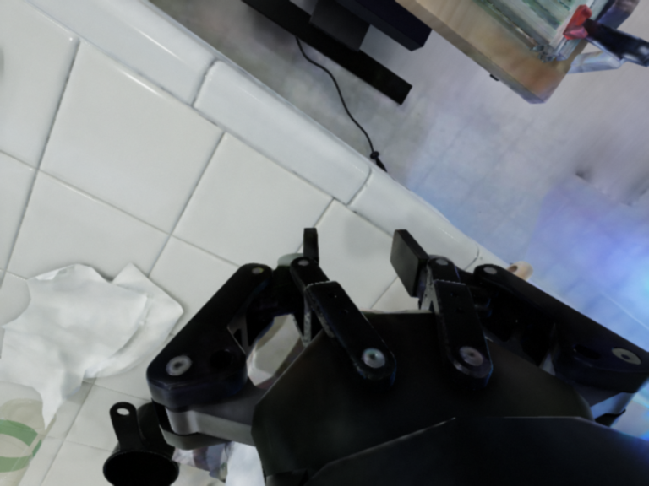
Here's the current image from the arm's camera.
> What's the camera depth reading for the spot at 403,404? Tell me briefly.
Roughly 0.069 meters from the viewpoint.
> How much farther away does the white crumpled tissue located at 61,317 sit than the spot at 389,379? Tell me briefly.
Roughly 0.217 meters.
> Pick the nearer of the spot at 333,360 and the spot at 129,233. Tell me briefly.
It's the spot at 333,360.
